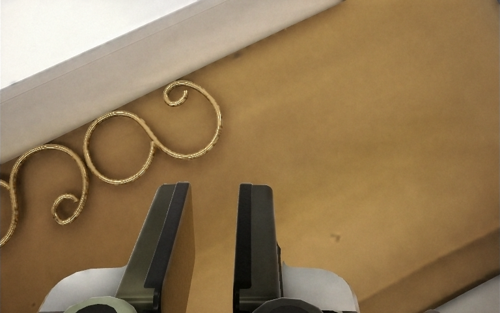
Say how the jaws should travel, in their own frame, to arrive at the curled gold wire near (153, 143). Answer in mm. Left 37 millimetres, down 22 millimetres, forward 104 millimetres
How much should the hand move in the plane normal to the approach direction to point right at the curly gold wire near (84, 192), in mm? Left 70 millimetres, down 43 millimetres
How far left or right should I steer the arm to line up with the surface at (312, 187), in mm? Right 38 millimetres
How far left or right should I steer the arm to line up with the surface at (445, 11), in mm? Right 105 millimetres
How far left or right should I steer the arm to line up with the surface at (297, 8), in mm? Right 29 millimetres
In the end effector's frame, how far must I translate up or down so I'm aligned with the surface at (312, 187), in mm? Down 42 millimetres
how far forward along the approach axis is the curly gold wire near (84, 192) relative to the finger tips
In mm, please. 93 millimetres
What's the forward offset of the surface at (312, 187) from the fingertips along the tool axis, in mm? 97 millimetres
